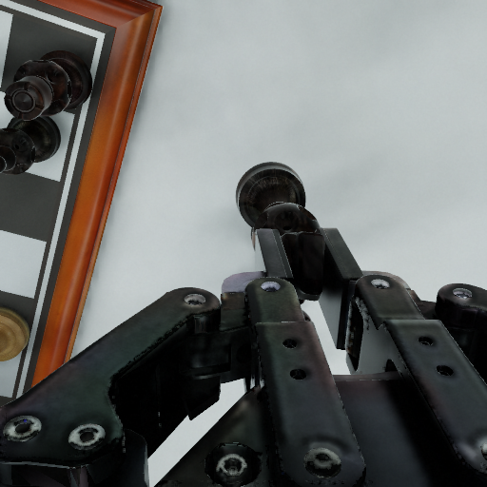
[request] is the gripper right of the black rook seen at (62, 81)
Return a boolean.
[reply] true
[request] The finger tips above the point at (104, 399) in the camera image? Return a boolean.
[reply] true
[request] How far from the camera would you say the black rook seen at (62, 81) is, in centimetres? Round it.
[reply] roughly 23 cm
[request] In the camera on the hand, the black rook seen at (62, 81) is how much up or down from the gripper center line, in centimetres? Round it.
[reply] up: 5 cm
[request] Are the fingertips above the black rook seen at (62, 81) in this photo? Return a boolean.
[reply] false
